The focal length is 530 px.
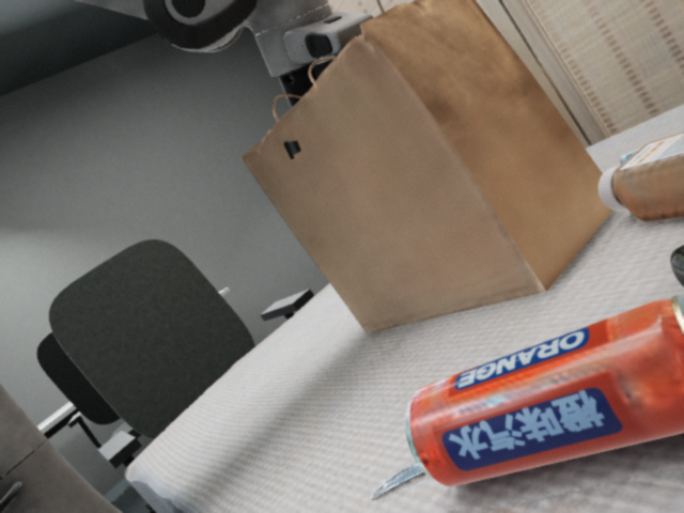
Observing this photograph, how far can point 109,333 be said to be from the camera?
1.578 metres

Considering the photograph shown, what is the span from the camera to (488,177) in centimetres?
44.7

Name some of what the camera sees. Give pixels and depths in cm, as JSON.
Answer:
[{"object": "silver knife", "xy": [400, 477], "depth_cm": 34.2}, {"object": "brown paper bag", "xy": [388, 168], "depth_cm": 49.9}, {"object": "orange drink can", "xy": [639, 356], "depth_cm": 21.9}]

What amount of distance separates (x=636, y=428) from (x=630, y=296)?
0.529ft

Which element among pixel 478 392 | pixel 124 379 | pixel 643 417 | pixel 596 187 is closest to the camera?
pixel 643 417

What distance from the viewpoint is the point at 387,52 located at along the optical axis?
433 mm

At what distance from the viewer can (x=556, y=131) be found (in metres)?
0.509

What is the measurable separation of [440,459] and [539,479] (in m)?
0.049

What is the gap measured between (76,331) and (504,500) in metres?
1.542

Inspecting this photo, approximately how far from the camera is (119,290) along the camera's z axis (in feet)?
5.351

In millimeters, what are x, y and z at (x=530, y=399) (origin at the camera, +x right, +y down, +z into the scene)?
(88, 66, 246)

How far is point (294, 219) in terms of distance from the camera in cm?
64.5

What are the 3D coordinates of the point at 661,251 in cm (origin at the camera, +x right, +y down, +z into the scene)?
(23.4, -0.4, 38.8)

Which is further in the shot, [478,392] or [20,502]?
[20,502]

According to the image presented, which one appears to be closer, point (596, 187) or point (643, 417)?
point (643, 417)

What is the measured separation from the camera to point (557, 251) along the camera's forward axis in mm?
468

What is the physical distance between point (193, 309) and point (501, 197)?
1.410m

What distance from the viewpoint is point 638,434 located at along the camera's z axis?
22.7 centimetres
